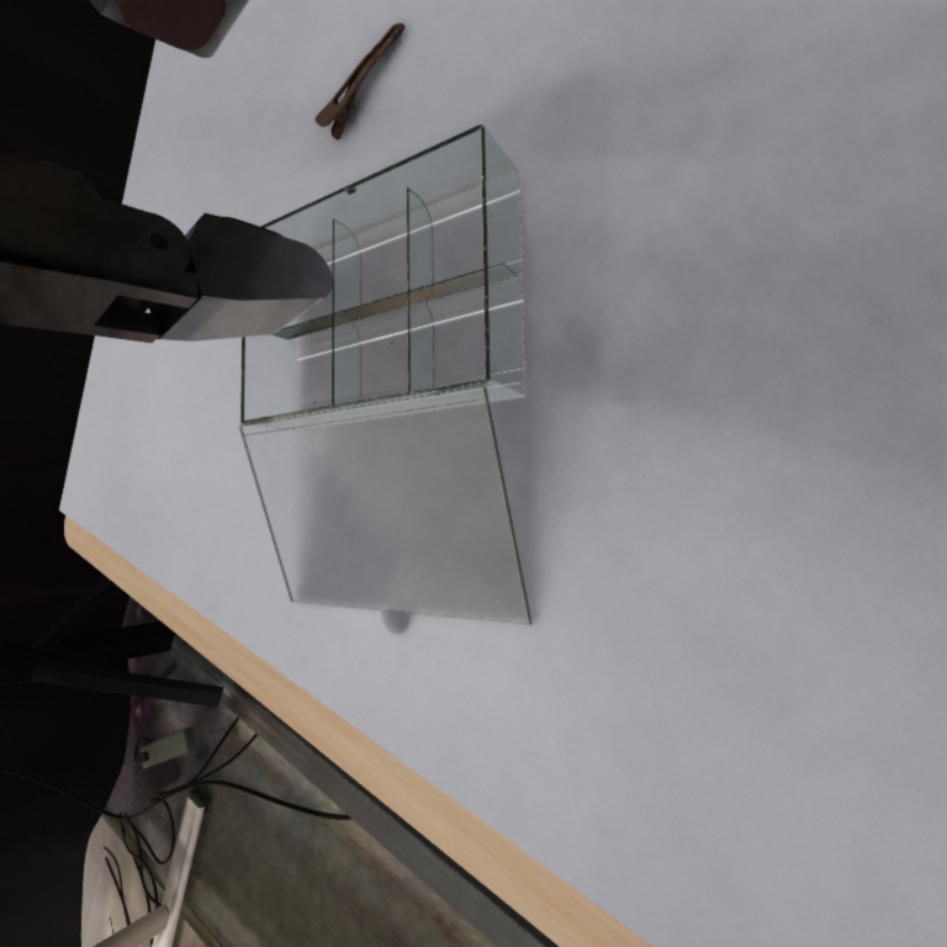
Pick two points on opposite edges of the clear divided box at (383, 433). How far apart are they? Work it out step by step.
True size ~ 25.8 cm
Edges: (377, 171), (388, 629)
Size in pixels = sqrt((388 - 377)**2 + (629 - 171)**2) = 458 px
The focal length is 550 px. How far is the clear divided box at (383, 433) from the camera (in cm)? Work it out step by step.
Depth = focal length * true size / size in pixels = 550 * 25.8 / 458 = 31.0 cm
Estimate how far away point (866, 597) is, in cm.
20.3
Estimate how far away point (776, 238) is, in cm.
22.7
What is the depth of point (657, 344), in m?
0.250
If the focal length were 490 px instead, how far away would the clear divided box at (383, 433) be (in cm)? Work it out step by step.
Depth = focal length * true size / size in pixels = 490 * 25.8 / 458 = 27.6 cm
